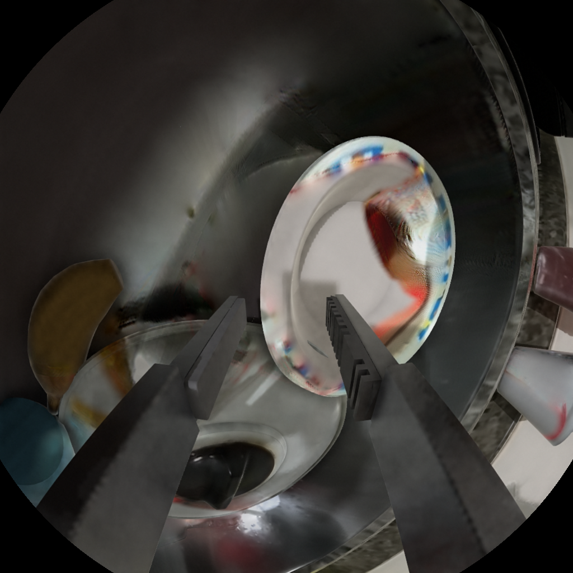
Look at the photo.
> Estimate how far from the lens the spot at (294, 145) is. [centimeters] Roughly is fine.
roughly 13cm
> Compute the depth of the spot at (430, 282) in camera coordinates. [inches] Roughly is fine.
roughly 7in
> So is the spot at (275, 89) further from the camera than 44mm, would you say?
yes
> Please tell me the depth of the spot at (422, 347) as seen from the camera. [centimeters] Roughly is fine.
roughly 18cm
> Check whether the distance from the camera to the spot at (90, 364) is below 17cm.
yes
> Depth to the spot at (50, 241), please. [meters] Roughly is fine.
roughly 0.07m
